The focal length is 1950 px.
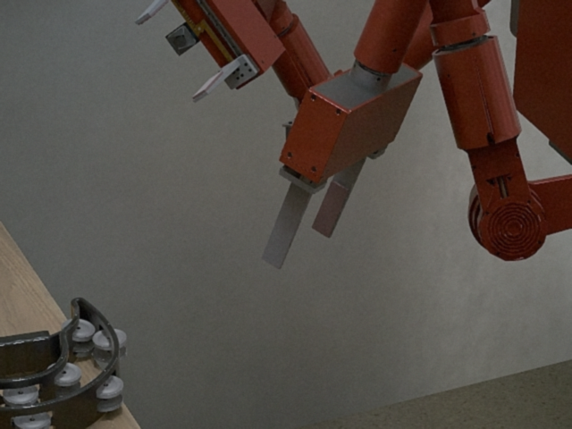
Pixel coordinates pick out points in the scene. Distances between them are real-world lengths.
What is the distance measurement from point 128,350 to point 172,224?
0.236 metres

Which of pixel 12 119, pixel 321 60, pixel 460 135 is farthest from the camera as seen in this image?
pixel 12 119

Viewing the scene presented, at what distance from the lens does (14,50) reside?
9.694 ft

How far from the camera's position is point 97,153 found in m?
3.089

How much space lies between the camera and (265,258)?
1.776 meters

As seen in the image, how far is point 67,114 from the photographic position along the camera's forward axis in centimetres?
303.8

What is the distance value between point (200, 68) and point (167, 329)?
0.469 m

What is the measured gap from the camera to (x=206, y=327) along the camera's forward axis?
10.888 ft

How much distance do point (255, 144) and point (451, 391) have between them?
0.693 meters

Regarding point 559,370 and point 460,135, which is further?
point 559,370

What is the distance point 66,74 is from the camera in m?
3.008

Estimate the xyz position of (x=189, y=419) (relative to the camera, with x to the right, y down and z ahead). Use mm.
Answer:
(-168, 356, 3385)

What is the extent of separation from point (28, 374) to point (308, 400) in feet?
4.814

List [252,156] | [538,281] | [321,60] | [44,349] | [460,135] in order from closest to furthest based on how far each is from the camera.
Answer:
[460,135] → [44,349] → [321,60] → [252,156] → [538,281]

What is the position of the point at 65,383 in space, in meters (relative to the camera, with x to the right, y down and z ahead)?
(-0.225, 0.173, 1.989)

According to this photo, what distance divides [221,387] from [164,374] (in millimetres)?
117

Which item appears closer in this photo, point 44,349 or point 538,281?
point 44,349

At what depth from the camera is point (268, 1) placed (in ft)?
7.804

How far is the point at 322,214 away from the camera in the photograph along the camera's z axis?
72.97 inches

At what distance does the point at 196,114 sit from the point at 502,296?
2.480 ft

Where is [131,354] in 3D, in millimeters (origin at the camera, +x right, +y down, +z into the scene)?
(-259, 235, 3278)

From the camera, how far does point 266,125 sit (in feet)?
10.490

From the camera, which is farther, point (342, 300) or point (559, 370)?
point (559, 370)
